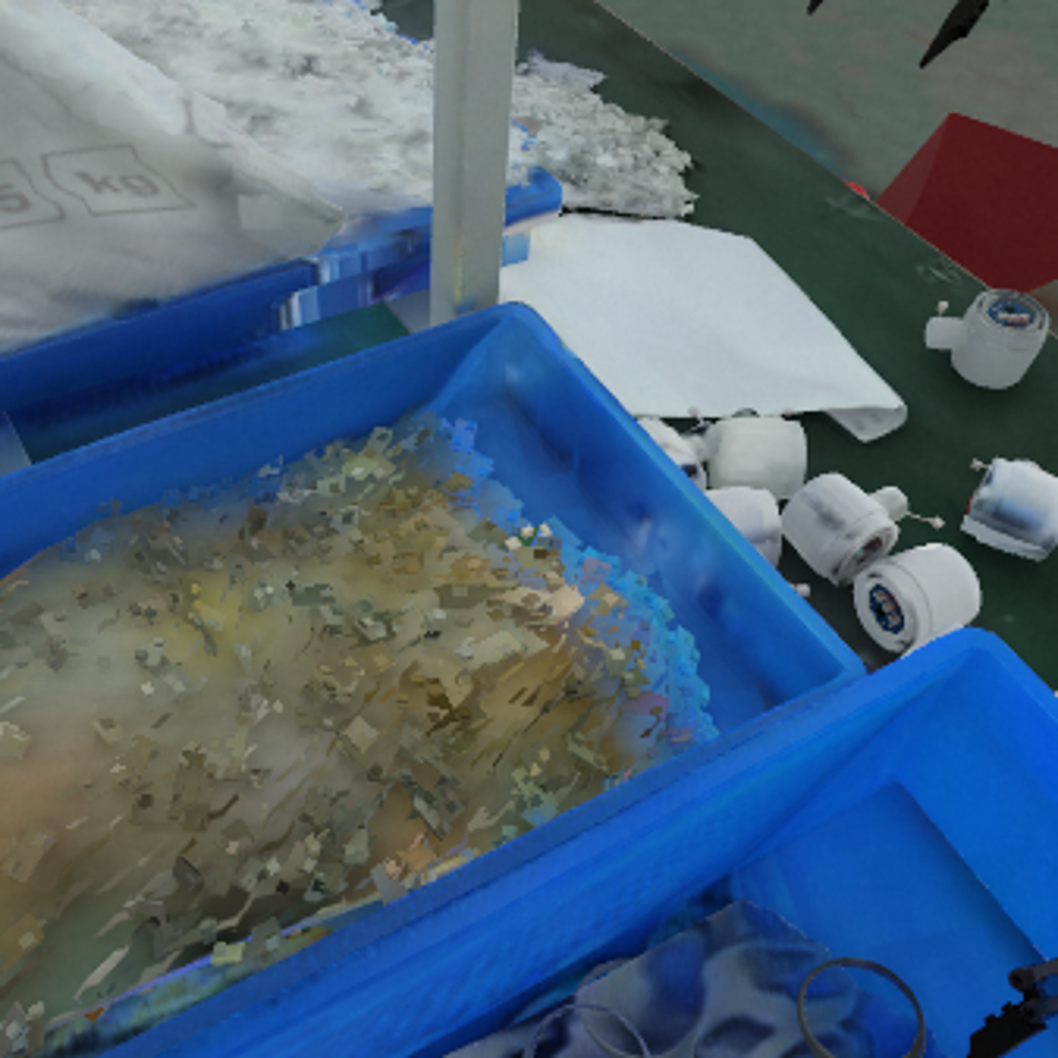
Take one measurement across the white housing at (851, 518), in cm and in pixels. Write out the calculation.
Physical size ≈ 8.3 cm
Edges: (797, 552), (898, 490)
Size in the image = √((898 - 797)² + (552 - 490)²) = 119 px
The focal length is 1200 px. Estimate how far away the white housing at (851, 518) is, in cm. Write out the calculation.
Distance = focal length × physical size / size in the image = 1200 × 8.3 / 119 = 83.7 cm
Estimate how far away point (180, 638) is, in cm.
70.0
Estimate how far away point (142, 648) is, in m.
0.693
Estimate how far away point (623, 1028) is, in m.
0.585
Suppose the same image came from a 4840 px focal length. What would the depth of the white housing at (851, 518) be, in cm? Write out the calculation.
Distance = focal length × physical size / size in the image = 4840 × 8.3 / 119 = 337.6 cm
